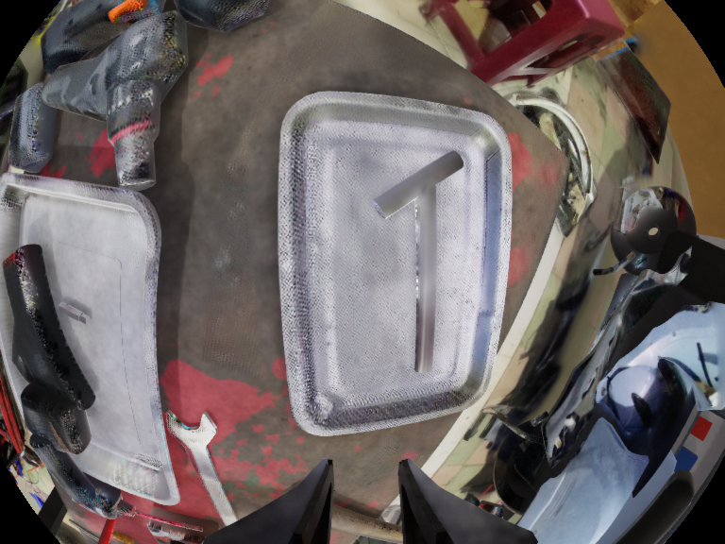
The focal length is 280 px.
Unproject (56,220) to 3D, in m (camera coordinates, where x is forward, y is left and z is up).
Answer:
(0.147, 0.291, 0.049)

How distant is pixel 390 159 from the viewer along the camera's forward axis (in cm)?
21.0

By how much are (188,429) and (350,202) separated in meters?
0.266

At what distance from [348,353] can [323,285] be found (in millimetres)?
65

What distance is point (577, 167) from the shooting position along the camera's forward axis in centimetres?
71.2

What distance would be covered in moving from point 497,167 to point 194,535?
56.5cm

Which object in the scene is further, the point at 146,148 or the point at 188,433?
the point at 188,433

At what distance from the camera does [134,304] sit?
0.603 ft

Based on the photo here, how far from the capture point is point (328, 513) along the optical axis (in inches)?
3.45

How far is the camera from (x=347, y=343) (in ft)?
0.762

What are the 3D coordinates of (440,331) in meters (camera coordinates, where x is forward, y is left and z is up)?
(0.251, -0.073, -0.055)

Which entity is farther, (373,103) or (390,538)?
(390,538)

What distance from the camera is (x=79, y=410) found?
0.151m

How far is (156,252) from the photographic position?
0.148m

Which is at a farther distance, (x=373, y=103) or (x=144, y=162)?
(x=373, y=103)

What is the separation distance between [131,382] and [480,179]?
38.5 cm

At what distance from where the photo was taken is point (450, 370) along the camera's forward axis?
26.4 cm
